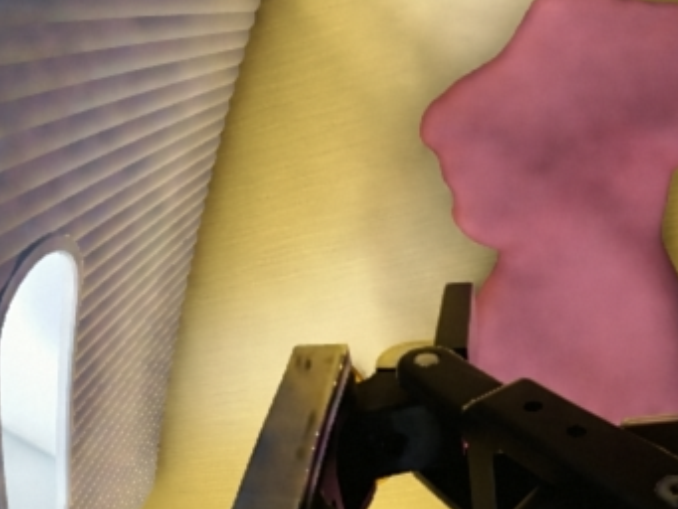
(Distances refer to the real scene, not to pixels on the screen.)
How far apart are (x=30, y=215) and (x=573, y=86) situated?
14.3 cm

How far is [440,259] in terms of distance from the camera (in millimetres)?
227

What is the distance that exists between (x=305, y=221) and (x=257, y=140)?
3.4 cm

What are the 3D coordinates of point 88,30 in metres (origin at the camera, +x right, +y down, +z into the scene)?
(-0.048, -0.040, 0.110)

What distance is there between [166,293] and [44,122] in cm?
11.8

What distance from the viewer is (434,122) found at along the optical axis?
0.195m

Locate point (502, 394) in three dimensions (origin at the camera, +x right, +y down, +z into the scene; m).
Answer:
(0.024, 0.022, 0.095)

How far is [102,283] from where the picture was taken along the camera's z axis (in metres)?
0.164

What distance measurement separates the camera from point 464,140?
0.618 feet

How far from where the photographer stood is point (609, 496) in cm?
7.1

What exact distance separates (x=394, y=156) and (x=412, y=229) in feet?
0.088

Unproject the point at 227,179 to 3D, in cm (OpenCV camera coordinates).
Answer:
(-4.1, -2.6, 23.4)

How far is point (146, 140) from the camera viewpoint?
160mm

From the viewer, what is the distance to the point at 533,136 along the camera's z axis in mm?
177

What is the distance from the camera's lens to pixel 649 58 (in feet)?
0.519

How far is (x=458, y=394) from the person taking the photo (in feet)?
0.344

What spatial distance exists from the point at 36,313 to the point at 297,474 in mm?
217
